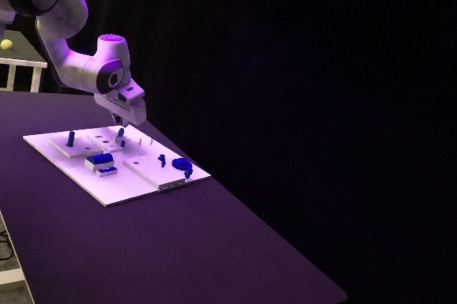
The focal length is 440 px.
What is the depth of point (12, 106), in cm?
140.7
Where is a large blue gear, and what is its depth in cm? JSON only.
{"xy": [186, 164], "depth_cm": 128.2}
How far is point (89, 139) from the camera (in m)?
1.307
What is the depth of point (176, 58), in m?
2.095
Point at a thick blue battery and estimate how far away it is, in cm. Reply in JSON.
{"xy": [93, 159], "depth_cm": 112.4}
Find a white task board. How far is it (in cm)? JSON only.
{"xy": [126, 183], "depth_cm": 111.1}
